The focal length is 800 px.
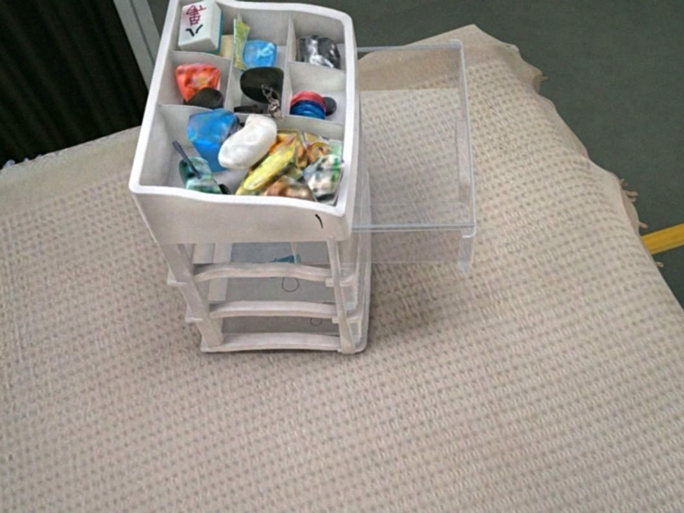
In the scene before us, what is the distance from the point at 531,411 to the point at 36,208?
556mm

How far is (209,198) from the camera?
558mm

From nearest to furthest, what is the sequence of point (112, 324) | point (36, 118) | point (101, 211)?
point (112, 324)
point (101, 211)
point (36, 118)

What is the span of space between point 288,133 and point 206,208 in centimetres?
8.8

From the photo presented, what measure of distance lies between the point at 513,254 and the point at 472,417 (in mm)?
177

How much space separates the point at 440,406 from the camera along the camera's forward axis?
70.8 cm

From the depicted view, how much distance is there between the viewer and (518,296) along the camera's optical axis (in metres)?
0.76

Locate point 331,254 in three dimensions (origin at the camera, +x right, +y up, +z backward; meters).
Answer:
(-0.008, 0.001, -0.604)

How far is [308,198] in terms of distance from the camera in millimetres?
576

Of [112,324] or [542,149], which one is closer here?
[112,324]

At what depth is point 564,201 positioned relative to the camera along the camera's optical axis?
818 mm

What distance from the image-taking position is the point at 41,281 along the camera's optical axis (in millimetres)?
812

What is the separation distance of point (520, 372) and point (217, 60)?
1.237 ft

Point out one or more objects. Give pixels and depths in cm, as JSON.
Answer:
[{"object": "white block", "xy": [209, 18], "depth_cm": 64.6}, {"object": "green yellow packet", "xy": [240, 33], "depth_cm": 66.5}]

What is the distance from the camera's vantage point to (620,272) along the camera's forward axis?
768 millimetres

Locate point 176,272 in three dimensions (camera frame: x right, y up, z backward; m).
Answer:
(-0.131, -0.013, -0.635)

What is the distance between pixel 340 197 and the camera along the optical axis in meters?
0.58

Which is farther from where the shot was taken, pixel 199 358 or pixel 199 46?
pixel 199 358
